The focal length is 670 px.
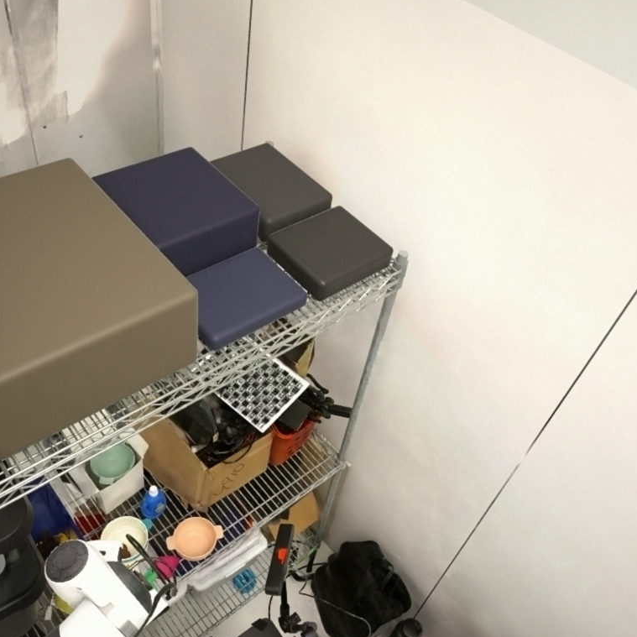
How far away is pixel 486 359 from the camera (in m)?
1.590

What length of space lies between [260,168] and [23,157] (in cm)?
83.1

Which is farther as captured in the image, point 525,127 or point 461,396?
point 461,396

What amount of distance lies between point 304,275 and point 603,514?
0.873m

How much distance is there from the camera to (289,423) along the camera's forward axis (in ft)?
6.362

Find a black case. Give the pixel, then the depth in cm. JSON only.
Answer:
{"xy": [335, 244], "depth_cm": 146.4}

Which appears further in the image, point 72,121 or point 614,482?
point 72,121

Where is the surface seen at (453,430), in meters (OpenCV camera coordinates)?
(0.363, 0.300, 1.796)

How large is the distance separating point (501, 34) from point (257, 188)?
61.9 centimetres

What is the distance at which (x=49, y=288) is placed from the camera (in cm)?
108.6

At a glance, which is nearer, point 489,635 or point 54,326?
point 54,326

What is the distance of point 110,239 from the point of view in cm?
118.4

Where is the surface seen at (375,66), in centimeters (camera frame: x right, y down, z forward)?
(12.4, -54.8, 145.6)

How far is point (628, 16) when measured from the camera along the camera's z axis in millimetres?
1038

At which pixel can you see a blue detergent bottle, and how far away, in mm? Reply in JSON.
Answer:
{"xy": [158, 498], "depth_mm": 1875}

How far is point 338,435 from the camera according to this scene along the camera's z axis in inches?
89.36

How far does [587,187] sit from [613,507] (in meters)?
0.738

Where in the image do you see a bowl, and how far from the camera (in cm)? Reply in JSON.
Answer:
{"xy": [202, 538], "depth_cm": 190.8}

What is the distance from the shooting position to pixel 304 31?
5.151 feet

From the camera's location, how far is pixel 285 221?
1511 mm

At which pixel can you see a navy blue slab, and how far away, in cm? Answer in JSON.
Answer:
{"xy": [235, 303], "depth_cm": 132.9}
